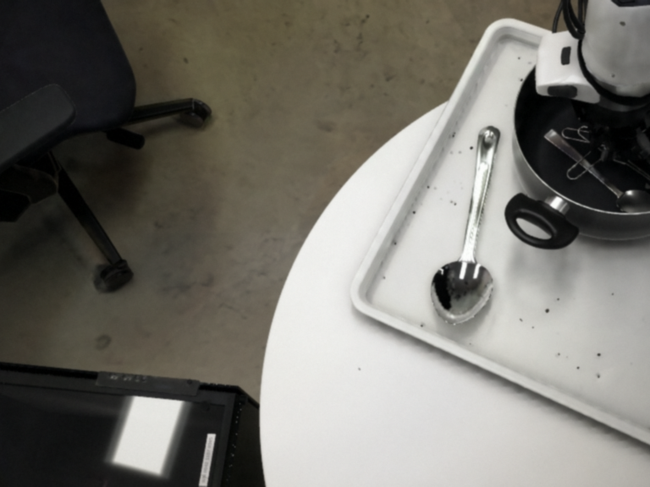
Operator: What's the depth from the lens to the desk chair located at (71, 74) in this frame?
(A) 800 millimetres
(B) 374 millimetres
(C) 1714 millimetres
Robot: C
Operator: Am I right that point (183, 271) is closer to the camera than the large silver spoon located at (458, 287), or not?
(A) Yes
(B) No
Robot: B
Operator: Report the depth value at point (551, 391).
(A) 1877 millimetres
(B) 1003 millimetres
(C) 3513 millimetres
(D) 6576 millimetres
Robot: B
